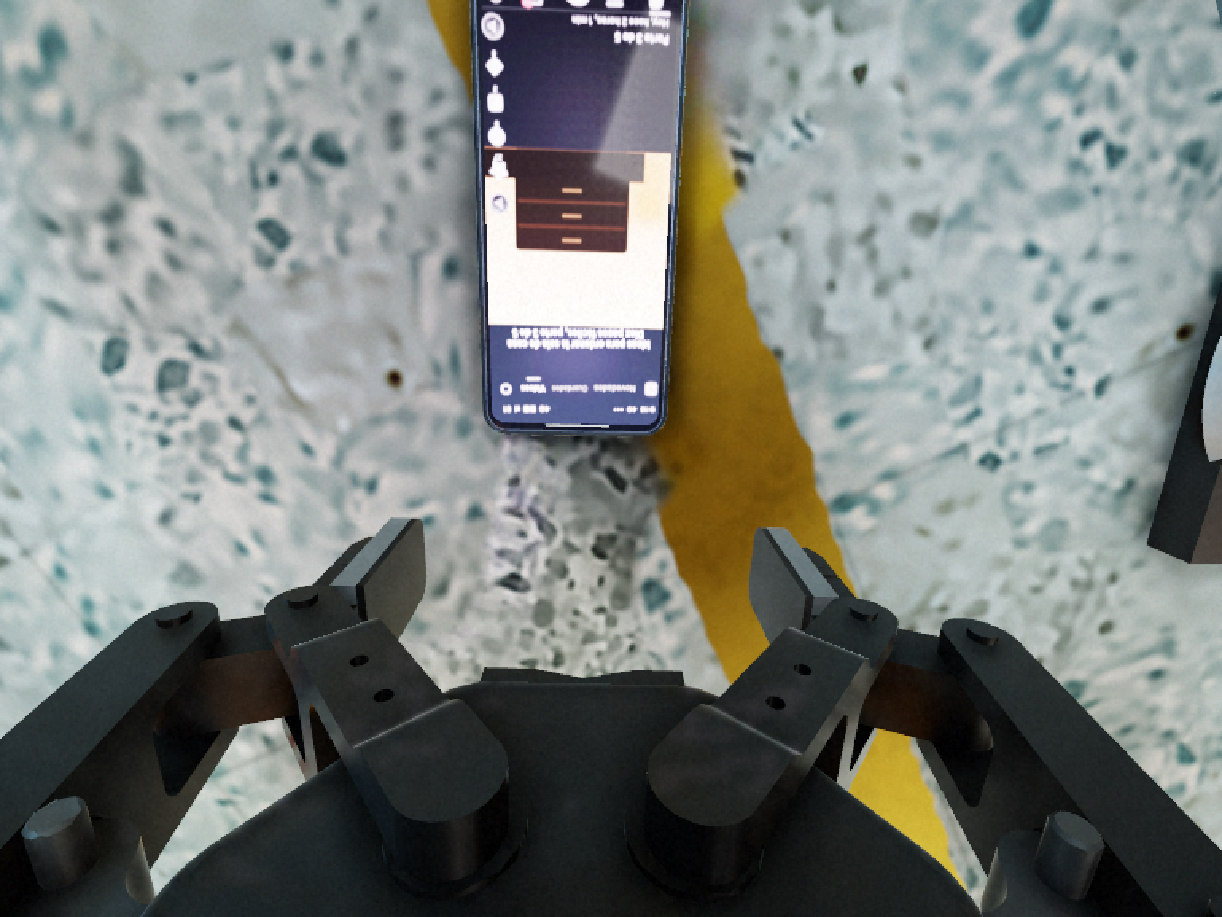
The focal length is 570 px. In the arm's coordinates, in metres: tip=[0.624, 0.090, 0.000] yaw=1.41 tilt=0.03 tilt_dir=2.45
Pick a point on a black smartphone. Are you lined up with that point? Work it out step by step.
Black smartphone: pixel (541, 142)
Going straight down, the gripper lands at: (590, 453)
Gap right in the image ~ -0.020 m
Gap up in the image ~ 0.119 m
Image right, in the arm's axes = (cos(yaw), sin(yaw)) = (cos(1.41), sin(1.41)) = (0.160, 0.987)
Image up, in the arm's axes = (-sin(yaw), cos(yaw)) = (-0.987, 0.160)
Move = gap right * image right + gap up * image up = -0.020 * (0.160, 0.987) + 0.119 * (-0.987, 0.160) = (-0.121, -0.001) m
Goal = tip + move = (0.624, 0.090) + (-0.121, -0.001) = (0.503, 0.089) m
Distance to move = sqrt((-0.121)**2 + (-0.001)**2) = 0.121 m
Lined up (within 0.02 m)? 0.121 >= 0.02, so no
